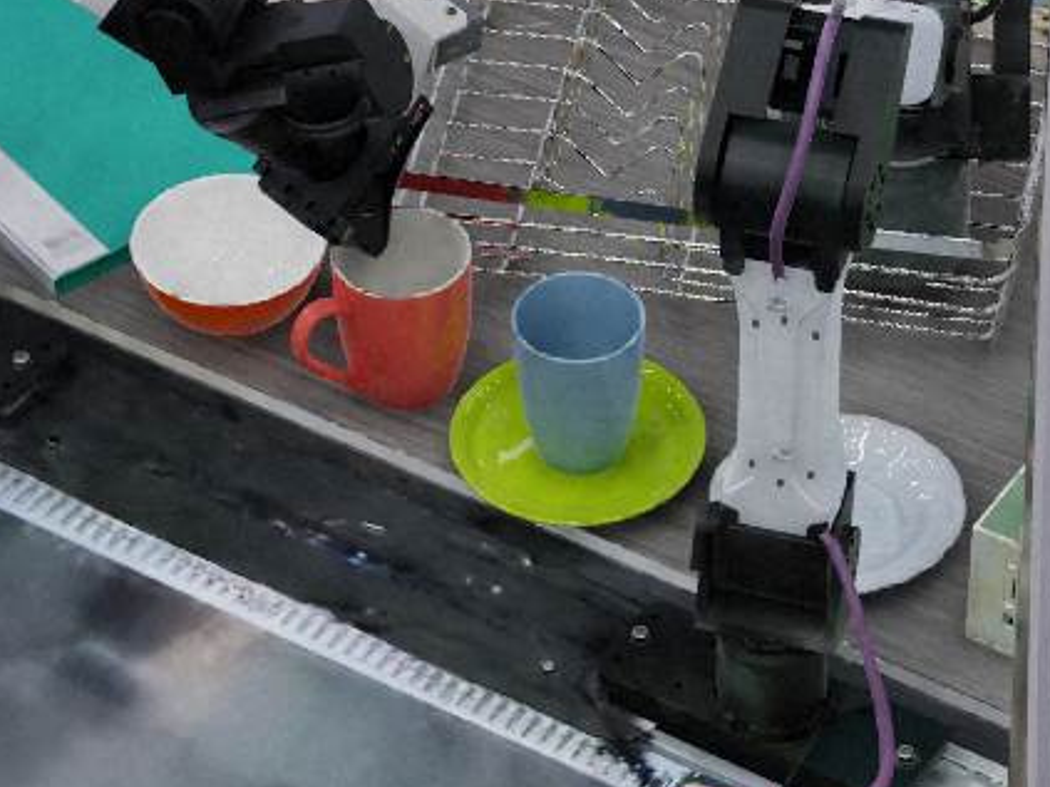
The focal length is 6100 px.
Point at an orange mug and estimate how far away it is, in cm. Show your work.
Pixel: (388, 331)
Opposite edges: (354, 392), (444, 214)
Size in the image = sqrt((444 - 354)^2 + (392 - 214)^2) = 199 px
True size: about 11.9 cm
Depth = focal length * true size / size in the image = 6100 * 11.9 / 199 = 364.8 cm
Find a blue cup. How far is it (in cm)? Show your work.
Pixel: (572, 400)
Opposite edges: (578, 270), (578, 476)
Size in the image = 476 - 270 = 206 px
True size: about 12.3 cm
Depth = focal length * true size / size in the image = 6100 * 12.3 / 206 = 364.2 cm
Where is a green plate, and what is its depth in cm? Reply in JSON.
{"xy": [495, 408], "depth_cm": 363.8}
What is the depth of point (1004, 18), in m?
3.615
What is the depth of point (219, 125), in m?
3.458
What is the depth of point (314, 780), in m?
3.435
